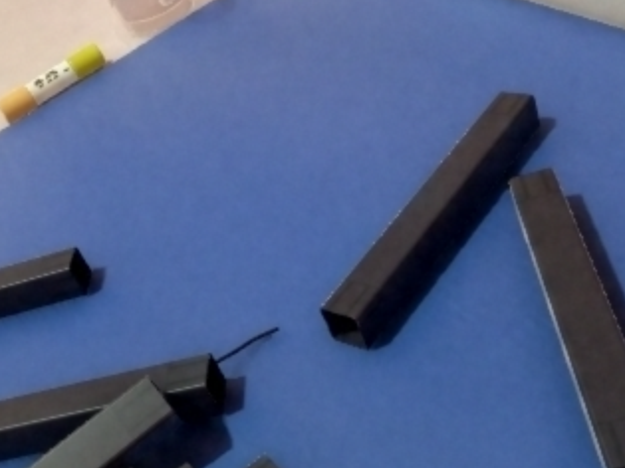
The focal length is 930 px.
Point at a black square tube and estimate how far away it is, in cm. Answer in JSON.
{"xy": [556, 233], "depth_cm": 39.7}
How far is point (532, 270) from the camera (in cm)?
41.5
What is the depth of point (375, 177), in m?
0.51
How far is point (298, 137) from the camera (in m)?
0.57
